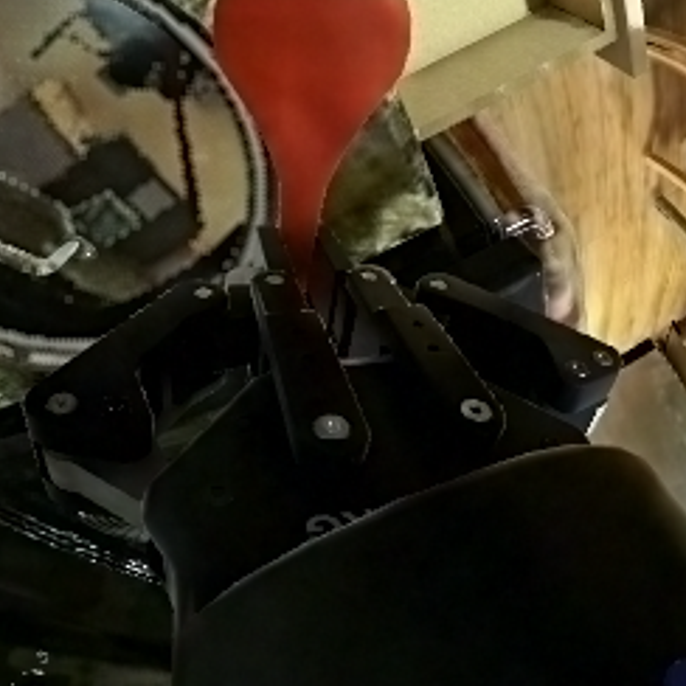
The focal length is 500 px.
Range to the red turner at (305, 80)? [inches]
4.7 in
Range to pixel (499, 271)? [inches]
12.0 in
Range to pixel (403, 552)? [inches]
1.7 in
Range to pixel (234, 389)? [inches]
13.1 in
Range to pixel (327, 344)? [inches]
3.8 in
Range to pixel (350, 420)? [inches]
3.2 in
